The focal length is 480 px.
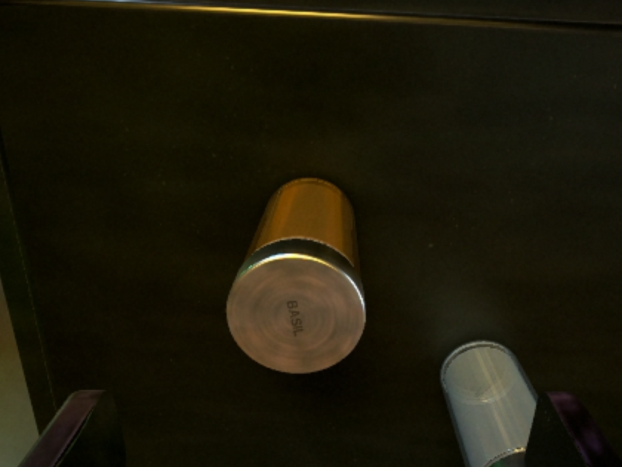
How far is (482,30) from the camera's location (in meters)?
0.200

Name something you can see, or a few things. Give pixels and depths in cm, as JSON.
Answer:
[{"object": "jar", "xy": [329, 211], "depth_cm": 18.7}]

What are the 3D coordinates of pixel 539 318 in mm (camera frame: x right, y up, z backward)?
(122, -45, -252)

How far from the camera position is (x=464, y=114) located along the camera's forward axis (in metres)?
0.214

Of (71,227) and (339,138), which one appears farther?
(71,227)

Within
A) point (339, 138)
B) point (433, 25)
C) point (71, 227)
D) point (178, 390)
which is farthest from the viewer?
point (178, 390)

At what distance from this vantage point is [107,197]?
0.238 m

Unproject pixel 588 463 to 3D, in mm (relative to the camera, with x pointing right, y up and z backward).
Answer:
(44, -37, -75)

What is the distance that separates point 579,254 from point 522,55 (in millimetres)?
103

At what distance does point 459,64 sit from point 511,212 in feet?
0.247

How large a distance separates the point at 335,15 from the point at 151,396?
0.229 metres

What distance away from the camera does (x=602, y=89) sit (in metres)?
0.207

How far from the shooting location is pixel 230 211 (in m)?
0.237

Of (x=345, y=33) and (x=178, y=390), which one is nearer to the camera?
(x=345, y=33)

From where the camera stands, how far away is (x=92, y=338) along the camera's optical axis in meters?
0.271

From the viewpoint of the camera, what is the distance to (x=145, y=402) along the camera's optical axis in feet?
0.940

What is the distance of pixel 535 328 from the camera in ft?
0.835

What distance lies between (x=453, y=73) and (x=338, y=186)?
0.072 meters
